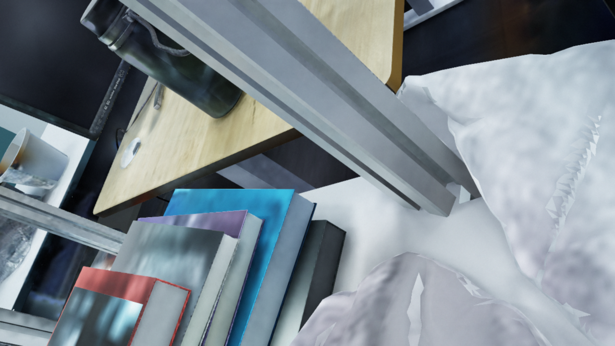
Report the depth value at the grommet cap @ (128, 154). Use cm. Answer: about 93.8 centimetres
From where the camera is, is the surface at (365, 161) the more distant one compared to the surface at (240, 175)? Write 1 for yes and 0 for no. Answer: 0
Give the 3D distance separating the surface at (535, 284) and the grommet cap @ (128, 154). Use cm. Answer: about 83.9 centimetres
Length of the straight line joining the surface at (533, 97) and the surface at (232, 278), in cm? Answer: about 30.6 centimetres
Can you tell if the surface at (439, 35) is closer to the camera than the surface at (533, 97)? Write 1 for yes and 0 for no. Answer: 0
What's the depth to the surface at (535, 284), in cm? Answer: about 31.3 centimetres
